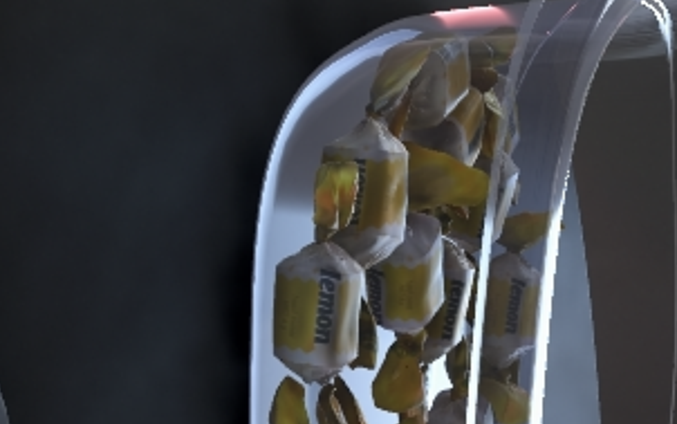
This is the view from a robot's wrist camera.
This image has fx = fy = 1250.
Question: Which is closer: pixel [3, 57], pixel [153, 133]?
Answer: Pixel [3, 57] is in front.

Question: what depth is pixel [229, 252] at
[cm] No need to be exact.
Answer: 20 centimeters, roughly.

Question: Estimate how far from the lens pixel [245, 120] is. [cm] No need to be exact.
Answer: It's about 20 centimeters away.

